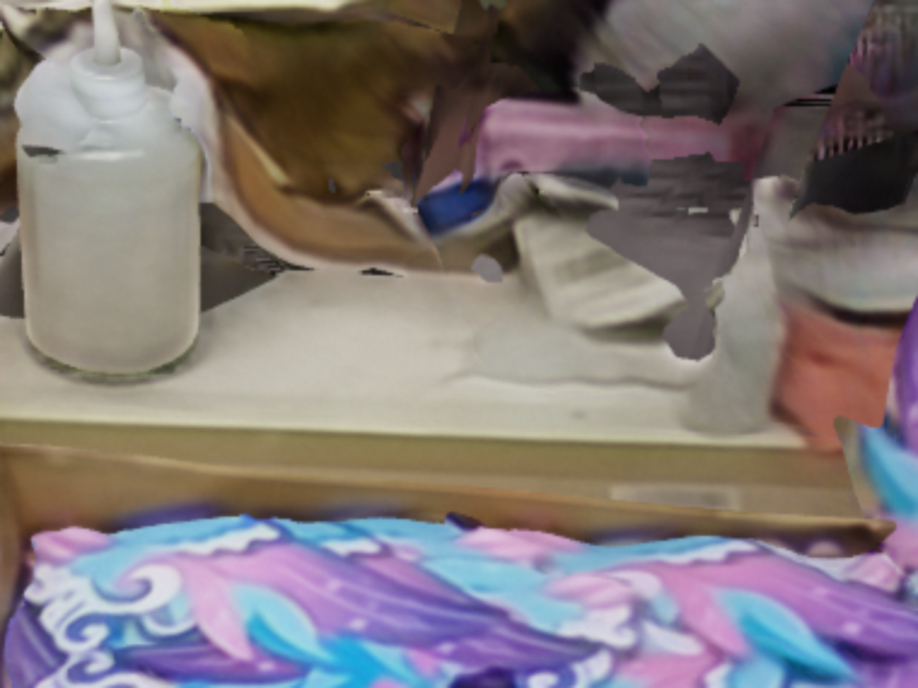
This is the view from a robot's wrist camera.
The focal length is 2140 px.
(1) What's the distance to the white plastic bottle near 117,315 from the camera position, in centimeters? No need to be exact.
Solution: ~87 centimeters
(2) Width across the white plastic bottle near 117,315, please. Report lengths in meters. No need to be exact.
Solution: ~0.07 meters
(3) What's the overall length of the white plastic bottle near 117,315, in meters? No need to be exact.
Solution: ~0.11 meters
